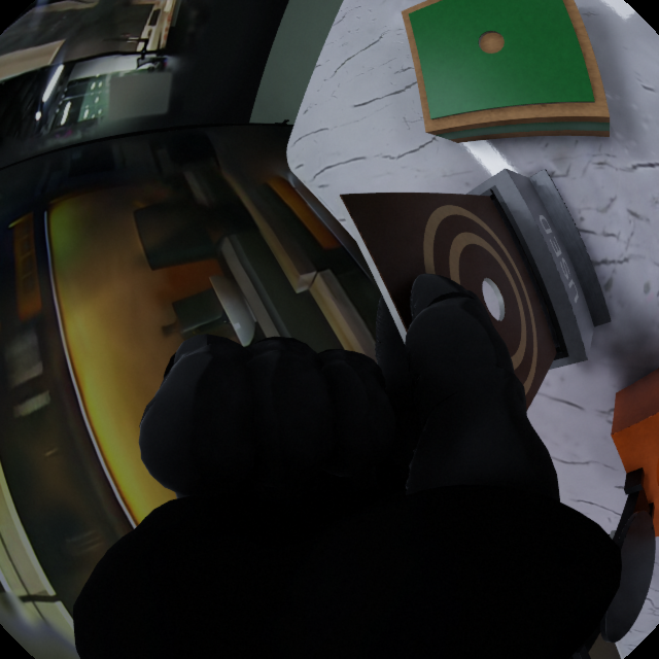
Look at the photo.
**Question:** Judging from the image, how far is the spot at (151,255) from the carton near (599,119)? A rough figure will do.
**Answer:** about 66cm

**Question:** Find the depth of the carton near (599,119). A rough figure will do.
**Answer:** about 12cm

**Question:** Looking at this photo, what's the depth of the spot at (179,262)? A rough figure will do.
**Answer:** about 52cm

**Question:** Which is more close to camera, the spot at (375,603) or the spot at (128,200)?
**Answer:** the spot at (375,603)

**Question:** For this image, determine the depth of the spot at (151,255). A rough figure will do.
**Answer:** about 50cm

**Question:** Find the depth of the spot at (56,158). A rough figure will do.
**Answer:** about 47cm

